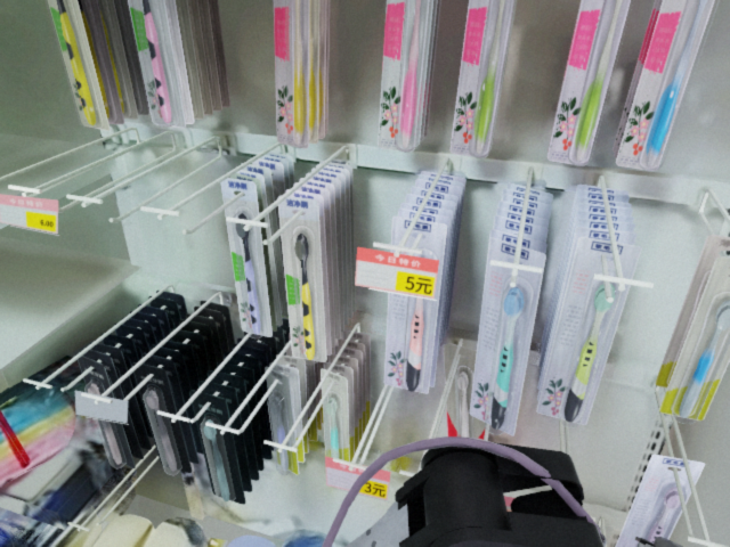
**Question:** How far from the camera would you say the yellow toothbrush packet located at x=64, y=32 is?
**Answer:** 59.2 cm.

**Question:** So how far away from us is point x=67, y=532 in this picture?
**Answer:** 120.1 cm.

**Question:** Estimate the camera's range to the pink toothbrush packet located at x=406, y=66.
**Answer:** 58.0 cm.

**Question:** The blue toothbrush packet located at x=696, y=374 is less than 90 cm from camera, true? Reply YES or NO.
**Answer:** YES.

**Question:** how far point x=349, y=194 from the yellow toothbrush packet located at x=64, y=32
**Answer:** 35.0 cm.

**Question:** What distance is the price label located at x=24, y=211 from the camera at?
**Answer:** 56.3 cm.

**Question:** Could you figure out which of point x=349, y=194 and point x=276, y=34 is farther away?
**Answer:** Point x=349, y=194.

